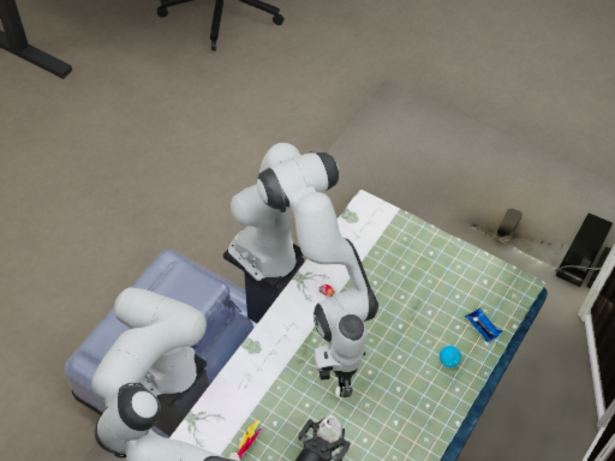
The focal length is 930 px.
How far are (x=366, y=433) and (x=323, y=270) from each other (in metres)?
0.570

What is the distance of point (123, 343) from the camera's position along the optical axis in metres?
2.348

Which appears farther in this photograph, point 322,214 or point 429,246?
point 429,246

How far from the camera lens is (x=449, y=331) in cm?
289.2

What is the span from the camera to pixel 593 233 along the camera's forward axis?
3961 mm

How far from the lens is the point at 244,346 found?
2850mm

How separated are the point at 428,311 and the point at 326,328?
0.557 metres

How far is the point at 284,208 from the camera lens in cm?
237.6

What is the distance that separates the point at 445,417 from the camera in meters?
2.729

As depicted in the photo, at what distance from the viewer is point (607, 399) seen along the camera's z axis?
3.432 meters

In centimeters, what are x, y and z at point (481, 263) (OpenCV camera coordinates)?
(56.5, 10.8, 303.9)

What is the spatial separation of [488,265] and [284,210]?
0.931 m

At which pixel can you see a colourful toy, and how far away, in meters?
[249,437], 2.672 meters

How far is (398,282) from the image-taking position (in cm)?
299.1

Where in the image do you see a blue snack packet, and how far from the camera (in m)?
(475, 316), 2.905 m

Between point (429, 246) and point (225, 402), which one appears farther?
point (429, 246)

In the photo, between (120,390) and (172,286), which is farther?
(172,286)

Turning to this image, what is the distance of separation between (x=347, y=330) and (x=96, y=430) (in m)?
0.677

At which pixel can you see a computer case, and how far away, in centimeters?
(581, 245), 392.5 centimeters

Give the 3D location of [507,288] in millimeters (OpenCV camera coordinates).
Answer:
(639, 186, 2986)
